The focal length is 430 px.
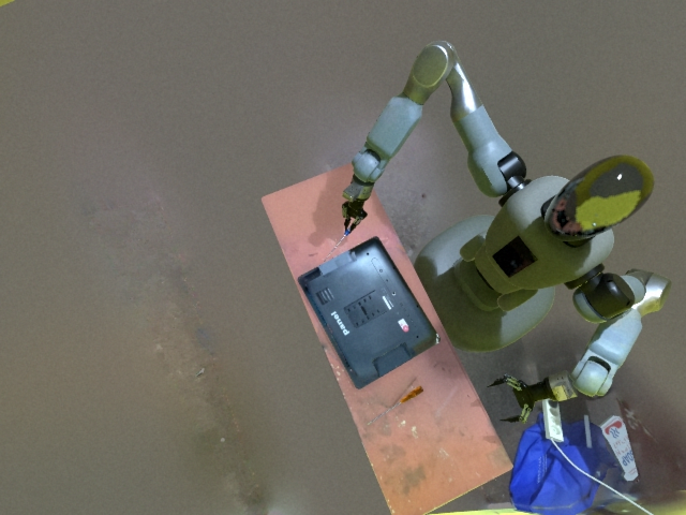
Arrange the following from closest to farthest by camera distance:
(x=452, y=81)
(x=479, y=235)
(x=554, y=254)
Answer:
1. (x=554, y=254)
2. (x=452, y=81)
3. (x=479, y=235)

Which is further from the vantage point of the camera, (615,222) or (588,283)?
(588,283)

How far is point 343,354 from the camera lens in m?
1.483

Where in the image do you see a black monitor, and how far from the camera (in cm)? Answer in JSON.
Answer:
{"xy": [379, 330], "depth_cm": 150.7}

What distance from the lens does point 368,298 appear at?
1.543 metres

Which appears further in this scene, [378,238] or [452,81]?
[378,238]

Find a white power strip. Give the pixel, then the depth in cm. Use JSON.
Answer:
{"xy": [553, 411], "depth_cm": 187.1}

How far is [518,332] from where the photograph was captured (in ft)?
5.823

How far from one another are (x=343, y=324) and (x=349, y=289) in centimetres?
13.0

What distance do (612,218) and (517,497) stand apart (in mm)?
1435

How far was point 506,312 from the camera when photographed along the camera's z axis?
1.780 meters

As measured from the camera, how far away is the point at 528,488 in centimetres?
176.5

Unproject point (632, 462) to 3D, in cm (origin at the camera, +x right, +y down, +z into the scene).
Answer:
(125.9, 89.1, 185.1)

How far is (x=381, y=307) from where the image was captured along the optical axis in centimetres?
153.2

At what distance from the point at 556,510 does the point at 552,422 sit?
0.334 m

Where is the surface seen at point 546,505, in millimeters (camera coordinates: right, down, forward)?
(794, 970, 1666)

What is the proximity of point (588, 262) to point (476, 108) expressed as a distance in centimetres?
47.7

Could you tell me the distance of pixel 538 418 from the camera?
189.4 cm

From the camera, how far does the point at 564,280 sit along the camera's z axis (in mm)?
1082

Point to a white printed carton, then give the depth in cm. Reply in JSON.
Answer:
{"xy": [616, 435], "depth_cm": 188.3}
